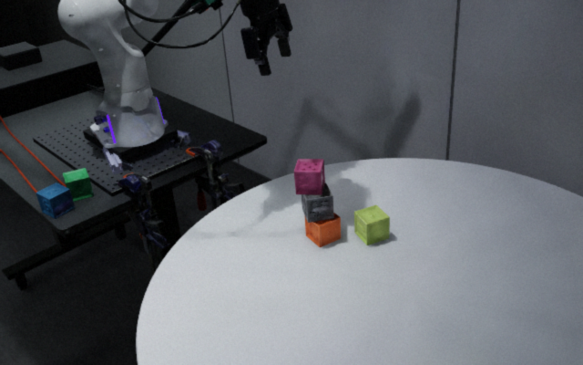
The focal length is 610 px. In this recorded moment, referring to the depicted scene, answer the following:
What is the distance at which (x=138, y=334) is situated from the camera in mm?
1053

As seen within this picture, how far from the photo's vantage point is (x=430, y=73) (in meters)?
2.013

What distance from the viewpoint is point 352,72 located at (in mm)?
2272

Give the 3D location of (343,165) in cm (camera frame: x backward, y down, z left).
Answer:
(-152.5, -4.2, -13.2)

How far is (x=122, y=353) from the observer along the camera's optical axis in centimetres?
203.9

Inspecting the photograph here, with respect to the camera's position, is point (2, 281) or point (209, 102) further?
point (209, 102)

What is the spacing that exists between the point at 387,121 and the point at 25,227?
5.591ft

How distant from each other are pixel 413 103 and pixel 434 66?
171 millimetres

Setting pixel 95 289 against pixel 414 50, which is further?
pixel 95 289

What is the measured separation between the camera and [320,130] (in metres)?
2.543

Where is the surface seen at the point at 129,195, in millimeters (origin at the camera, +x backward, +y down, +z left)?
(-1427, 31, 381)

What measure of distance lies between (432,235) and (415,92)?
952mm

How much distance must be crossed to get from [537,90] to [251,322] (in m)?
1.166

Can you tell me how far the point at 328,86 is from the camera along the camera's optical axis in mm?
2401

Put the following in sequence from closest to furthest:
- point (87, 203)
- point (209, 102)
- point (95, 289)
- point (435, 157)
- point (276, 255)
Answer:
point (276, 255) → point (87, 203) → point (435, 157) → point (95, 289) → point (209, 102)

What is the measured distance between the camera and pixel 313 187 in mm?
1200

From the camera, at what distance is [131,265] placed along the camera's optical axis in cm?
245.9
